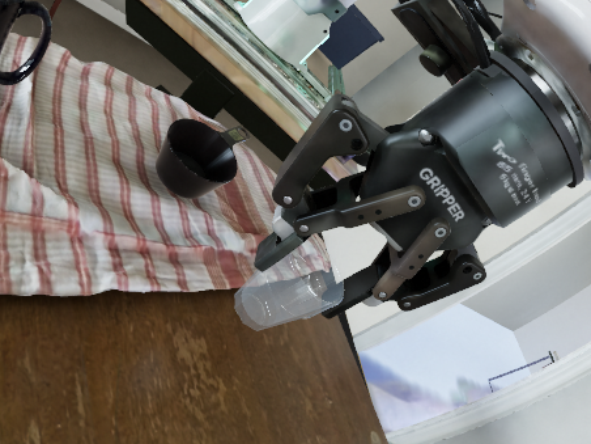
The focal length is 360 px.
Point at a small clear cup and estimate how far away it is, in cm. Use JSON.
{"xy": [313, 277], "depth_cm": 24.6}
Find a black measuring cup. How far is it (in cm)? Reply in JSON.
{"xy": [182, 156], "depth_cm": 35.3}
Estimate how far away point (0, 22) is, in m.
0.130
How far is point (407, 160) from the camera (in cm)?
16.0
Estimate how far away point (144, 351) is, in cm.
21.6
